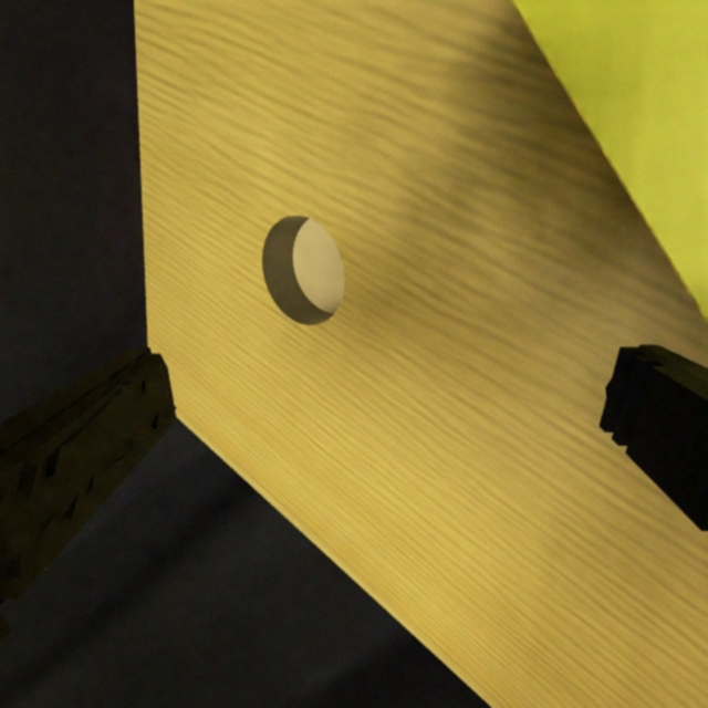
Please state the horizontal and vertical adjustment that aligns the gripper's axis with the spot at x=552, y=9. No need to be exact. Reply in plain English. For a straight-on approach to the spot at x=552, y=9, shift the end effector 2 cm right and 6 cm up.
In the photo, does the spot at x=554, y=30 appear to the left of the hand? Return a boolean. False
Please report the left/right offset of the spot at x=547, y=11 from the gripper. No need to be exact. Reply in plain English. Laterally, the spot at x=547, y=11 lies away from the gripper tips by 2 cm right.
